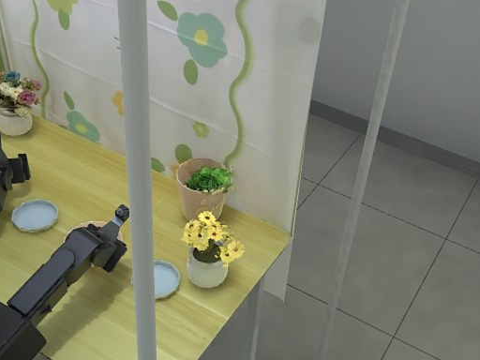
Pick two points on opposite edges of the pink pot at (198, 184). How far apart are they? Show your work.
Physical size: about 13.7 cm
Opposite edges: (179, 193), (234, 185)
Apparent size = sqrt((234 - 179)^2 + (193 - 185)^2) = 56 px
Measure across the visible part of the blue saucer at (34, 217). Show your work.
Physical size: about 10.6 cm
Opposite edges: (12, 215), (57, 215)
Apparent size = 57 - 12 = 45 px
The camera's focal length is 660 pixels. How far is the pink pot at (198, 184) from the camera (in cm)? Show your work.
Distance from the camera = focal length * physical size / apparent size = 660 * 13.7 / 56 = 161.5 cm
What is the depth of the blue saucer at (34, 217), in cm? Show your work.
Distance from the camera = focal length * physical size / apparent size = 660 * 10.6 / 45 = 155.5 cm
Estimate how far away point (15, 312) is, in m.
1.22
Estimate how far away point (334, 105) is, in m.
3.32
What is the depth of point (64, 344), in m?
1.35
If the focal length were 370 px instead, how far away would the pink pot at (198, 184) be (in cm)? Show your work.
Distance from the camera = focal length * physical size / apparent size = 370 * 13.7 / 56 = 90.5 cm
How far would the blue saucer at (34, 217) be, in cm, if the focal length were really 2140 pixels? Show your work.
Distance from the camera = focal length * physical size / apparent size = 2140 * 10.6 / 45 = 504.1 cm
